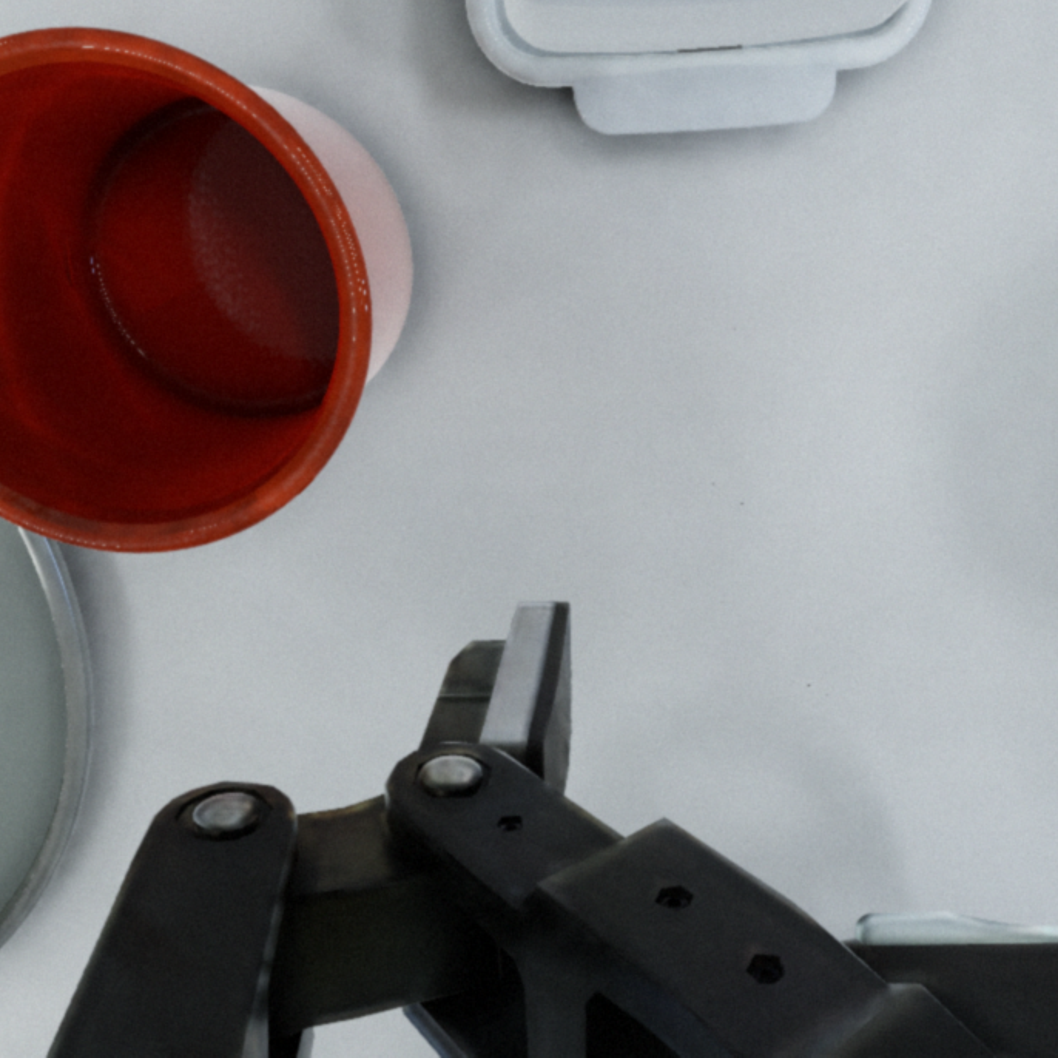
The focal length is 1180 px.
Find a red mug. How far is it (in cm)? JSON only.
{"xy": [105, 272], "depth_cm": 28.3}
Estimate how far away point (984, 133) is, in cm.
27.9
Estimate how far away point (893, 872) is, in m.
0.334
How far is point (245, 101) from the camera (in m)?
0.196
